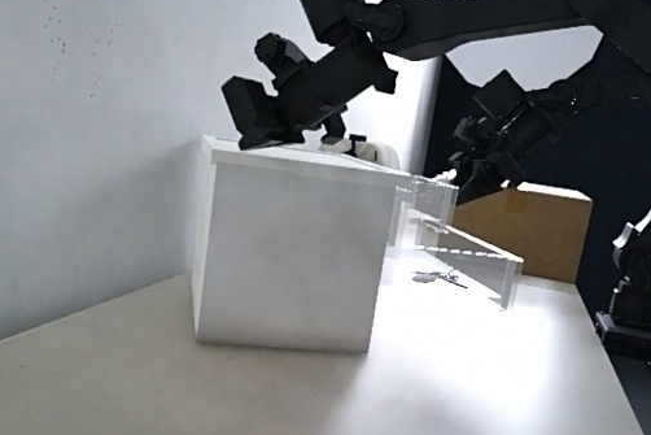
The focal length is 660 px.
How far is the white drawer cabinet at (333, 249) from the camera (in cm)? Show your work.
Real size: about 43.3 cm
Edges: (194, 238), (522, 264)
Size in pixels = sqrt((522 - 194)^2 + (264 - 238)^2) = 329 px
Depth = focal length * real size / size in pixels = 660 * 43.3 / 329 = 86.9 cm
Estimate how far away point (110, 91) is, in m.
0.841
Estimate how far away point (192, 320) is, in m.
0.896
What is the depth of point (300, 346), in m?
0.841
